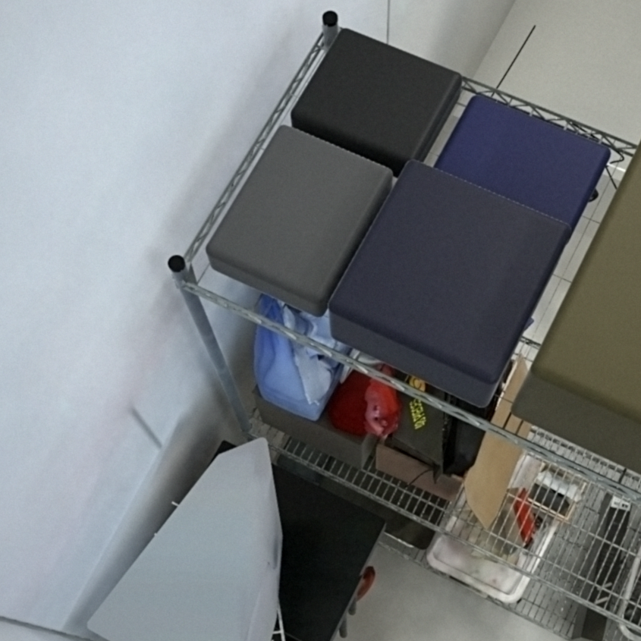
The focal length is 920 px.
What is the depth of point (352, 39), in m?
1.478
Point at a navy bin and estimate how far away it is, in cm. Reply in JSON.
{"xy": [409, 302], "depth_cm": 127.3}
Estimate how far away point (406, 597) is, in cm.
281.6
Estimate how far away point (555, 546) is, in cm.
284.1
